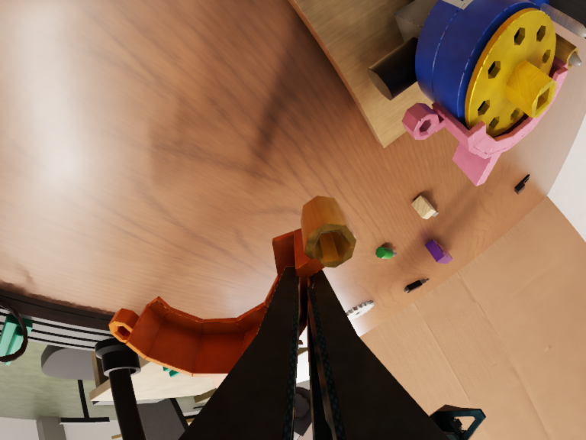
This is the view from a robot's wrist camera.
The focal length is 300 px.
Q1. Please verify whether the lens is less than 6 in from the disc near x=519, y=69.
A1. yep

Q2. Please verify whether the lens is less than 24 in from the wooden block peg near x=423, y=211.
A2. yep

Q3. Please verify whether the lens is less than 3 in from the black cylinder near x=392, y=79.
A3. nope

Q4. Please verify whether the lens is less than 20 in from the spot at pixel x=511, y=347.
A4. nope

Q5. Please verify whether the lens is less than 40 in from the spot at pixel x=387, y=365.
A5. yep

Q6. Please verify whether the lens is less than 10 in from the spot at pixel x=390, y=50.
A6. yep

